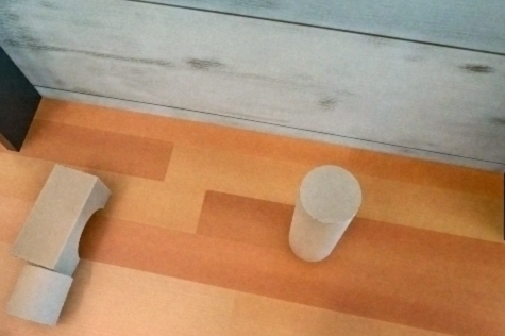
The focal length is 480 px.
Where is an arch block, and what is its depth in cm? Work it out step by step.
Location: (76, 195)
Edge pixels: (34, 205), (82, 230)
Span in the image = √((82 − 34)² + (230 − 205)²) = 54 px
Physical span ≈ 3.2 cm
Depth = focal length × physical span / span in the image = 480 × 3.2 / 54 = 28.4 cm
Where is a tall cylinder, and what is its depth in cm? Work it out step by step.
Location: (321, 233)
Edge pixels: (296, 200), (347, 226)
Span in the image = √((347 − 296)² + (226 − 200)²) = 57 px
Physical span ≈ 2.7 cm
Depth = focal length × physical span / span in the image = 480 × 2.7 / 57 = 22.7 cm
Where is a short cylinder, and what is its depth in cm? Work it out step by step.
Location: (45, 292)
Edge pixels: (15, 287), (63, 303)
Span in the image = √((63 − 15)² + (303 − 287)²) = 51 px
Physical span ≈ 2.8 cm
Depth = focal length × physical span / span in the image = 480 × 2.8 / 51 = 26.4 cm
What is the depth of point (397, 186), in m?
0.314
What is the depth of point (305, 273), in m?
0.293
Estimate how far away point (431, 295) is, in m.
0.286
